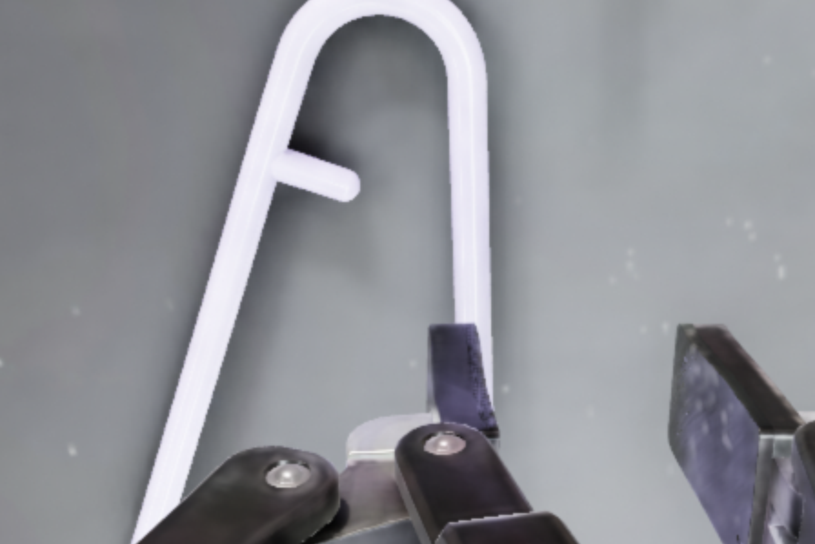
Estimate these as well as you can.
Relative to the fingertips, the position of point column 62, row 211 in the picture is higher.
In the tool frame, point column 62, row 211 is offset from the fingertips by 89 mm left, 18 mm up and 38 mm forward.
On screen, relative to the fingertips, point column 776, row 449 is lower.
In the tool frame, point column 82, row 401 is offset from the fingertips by 89 mm left, 22 mm down and 38 mm forward.
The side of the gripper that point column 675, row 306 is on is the right.
